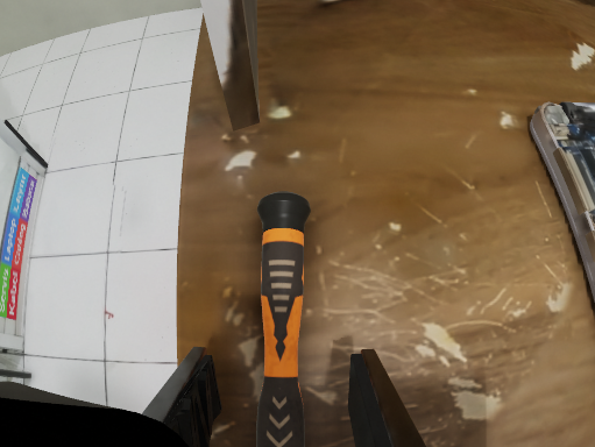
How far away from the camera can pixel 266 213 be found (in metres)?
0.131

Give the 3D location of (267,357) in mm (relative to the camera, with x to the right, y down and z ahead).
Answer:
(-10, 45, 116)

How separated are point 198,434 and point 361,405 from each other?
0.040 metres

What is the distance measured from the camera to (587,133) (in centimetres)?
15.1

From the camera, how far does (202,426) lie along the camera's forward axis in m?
0.078

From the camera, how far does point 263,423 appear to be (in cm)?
10.6

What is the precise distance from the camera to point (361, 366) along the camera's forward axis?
8.9 cm

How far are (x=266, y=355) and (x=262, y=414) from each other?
0.067ft

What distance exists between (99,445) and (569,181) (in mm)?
189

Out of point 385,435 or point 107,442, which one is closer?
point 107,442

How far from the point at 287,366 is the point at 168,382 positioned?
0.046 metres

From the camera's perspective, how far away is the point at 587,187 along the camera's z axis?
135 millimetres

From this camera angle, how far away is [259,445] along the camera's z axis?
0.342 feet

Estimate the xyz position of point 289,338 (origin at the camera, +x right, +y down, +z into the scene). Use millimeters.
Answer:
(-3, 38, 117)

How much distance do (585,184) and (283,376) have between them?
15.9 centimetres

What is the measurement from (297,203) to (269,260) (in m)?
0.023

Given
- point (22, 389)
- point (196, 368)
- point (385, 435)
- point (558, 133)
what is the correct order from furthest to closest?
point (558, 133) → point (196, 368) → point (385, 435) → point (22, 389)

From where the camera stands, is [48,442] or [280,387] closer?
[48,442]

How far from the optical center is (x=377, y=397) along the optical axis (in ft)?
0.240

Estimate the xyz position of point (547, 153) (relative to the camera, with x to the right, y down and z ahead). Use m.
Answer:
(0.126, -0.035, 0.152)

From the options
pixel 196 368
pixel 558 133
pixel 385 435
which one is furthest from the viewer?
pixel 558 133

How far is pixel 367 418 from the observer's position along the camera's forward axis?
0.067 m

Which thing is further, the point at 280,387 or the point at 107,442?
the point at 280,387
